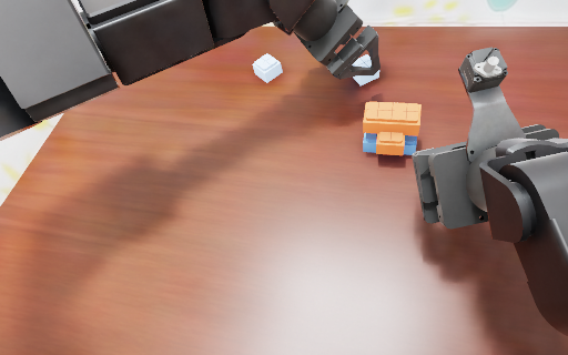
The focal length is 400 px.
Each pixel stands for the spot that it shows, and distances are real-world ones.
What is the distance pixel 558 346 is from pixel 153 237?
0.44 m

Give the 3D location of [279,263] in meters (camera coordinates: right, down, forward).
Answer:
(-0.006, 0.097, 0.446)

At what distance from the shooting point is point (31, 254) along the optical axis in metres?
0.51

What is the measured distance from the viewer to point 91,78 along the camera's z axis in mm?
341

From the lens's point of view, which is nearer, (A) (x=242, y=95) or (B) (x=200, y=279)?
(B) (x=200, y=279)

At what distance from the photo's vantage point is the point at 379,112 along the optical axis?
0.46 metres

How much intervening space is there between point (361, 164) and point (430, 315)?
19.4 cm

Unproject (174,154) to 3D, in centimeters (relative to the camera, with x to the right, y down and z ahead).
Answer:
(-15.5, -3.2, 56.3)

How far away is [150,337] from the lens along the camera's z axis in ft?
1.39

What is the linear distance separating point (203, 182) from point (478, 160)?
1.104 feet

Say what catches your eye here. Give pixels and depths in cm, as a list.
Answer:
- orange long brick (409, 117): 44.9 cm
- light blue square brick (264, 71): 59.8 cm

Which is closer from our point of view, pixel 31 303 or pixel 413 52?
pixel 31 303

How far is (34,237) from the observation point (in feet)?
1.72

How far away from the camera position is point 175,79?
653 millimetres

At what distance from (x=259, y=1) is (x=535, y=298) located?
1.133 feet

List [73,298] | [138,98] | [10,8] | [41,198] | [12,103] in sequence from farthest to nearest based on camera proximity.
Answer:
[138,98] → [41,198] → [73,298] → [12,103] → [10,8]

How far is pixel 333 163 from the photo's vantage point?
508mm

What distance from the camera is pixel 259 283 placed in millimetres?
437
